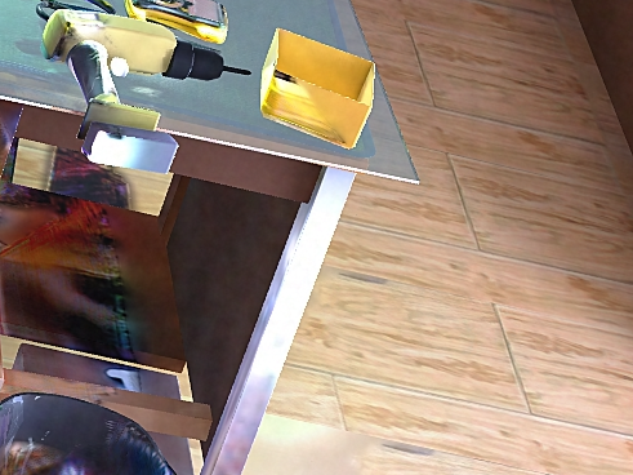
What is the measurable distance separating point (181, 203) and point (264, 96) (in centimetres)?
79.0

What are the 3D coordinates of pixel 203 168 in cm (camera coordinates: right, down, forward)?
(-13.0, -7.9, 431.6)

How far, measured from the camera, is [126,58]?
4251 millimetres

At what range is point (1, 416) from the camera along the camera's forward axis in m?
4.44

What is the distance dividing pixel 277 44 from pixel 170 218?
78.6 centimetres

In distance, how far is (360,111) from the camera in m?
4.26

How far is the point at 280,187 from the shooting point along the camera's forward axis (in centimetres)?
434.1

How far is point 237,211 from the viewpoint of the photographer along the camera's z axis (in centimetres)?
475.2

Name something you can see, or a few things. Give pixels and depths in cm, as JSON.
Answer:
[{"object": "yellow multimeter", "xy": [214, 26], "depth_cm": 441.0}, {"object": "yellow-green cordless drill", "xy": [128, 133], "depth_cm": 410.9}, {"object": "yellow box", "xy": [331, 110], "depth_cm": 426.5}]

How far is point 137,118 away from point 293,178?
281 millimetres

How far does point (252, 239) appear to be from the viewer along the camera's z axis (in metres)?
4.65

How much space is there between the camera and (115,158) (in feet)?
13.50

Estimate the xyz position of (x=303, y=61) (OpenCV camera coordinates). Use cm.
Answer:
(-1.5, -20.3, 436.5)

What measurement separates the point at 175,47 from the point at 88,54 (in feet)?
0.38

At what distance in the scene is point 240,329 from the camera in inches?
181.61
